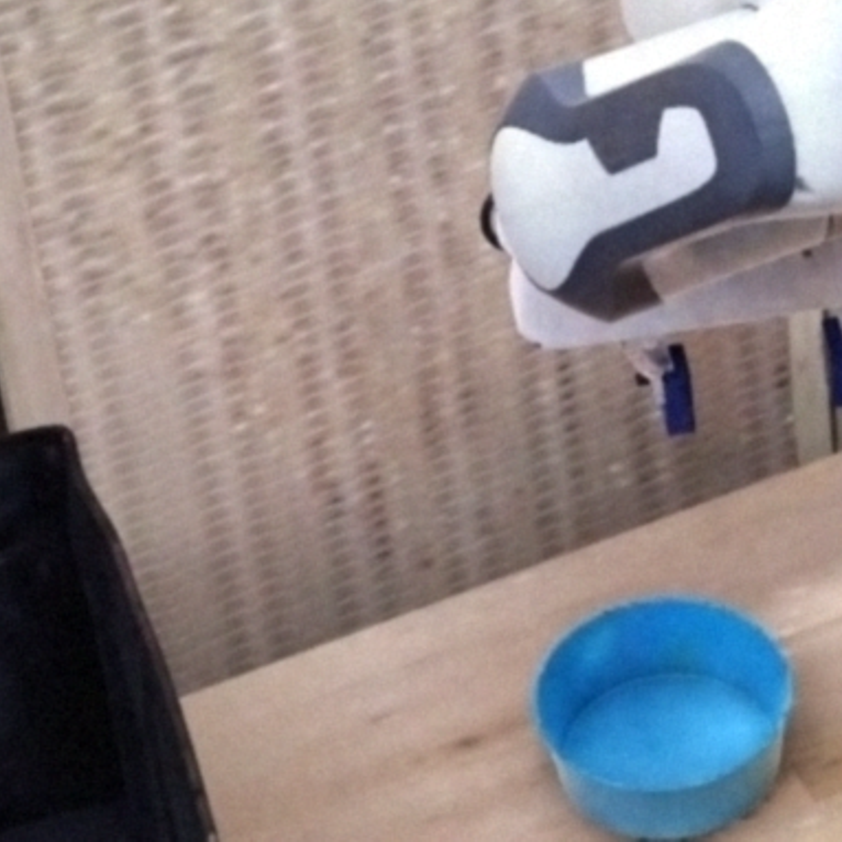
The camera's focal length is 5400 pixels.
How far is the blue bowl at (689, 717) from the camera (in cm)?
248.2
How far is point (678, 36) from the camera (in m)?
2.05
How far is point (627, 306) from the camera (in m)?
2.04
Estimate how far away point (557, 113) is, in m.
2.01
